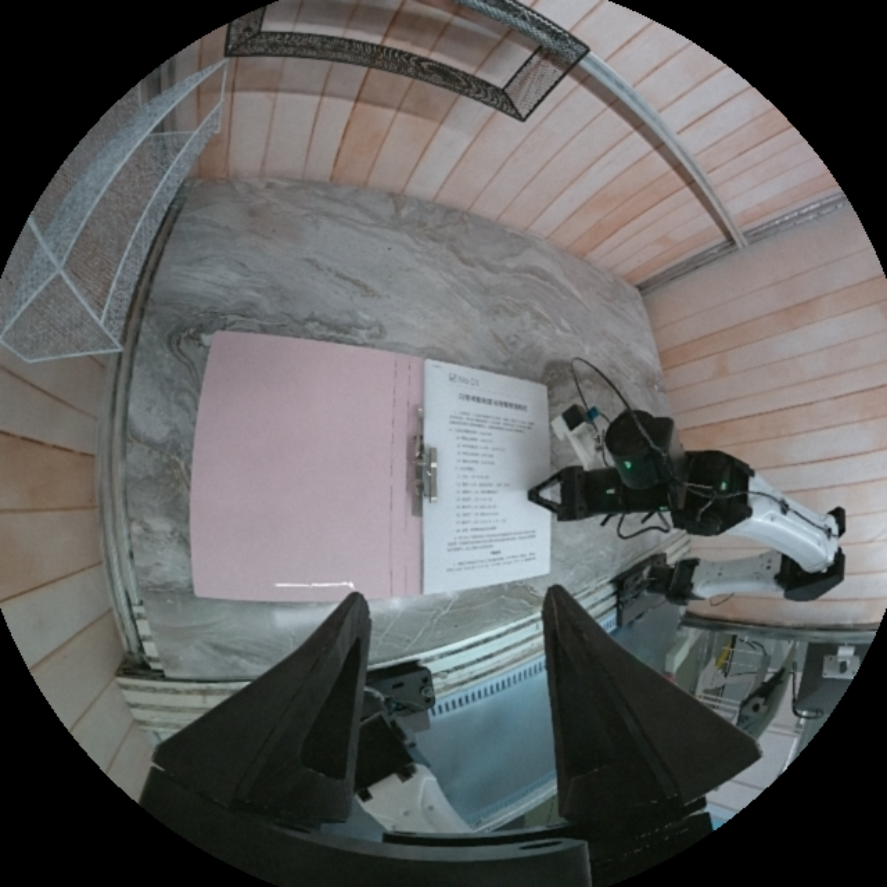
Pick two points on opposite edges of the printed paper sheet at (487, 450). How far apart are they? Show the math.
Real size ≈ 29.7 cm
Opposite edges: (487, 371), (487, 586)
Size in pixels = 586 − 371 = 215 px
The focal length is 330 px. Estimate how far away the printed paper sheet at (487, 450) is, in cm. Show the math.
Depth = focal length × real size / size in pixels = 330 × 29.7 / 215 = 45.6 cm
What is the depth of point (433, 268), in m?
0.45
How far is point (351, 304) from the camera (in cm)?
38.5
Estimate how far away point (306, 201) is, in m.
0.37
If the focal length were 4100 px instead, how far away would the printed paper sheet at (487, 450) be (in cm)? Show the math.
Depth = focal length × real size / size in pixels = 4100 × 29.7 / 215 = 566.4 cm
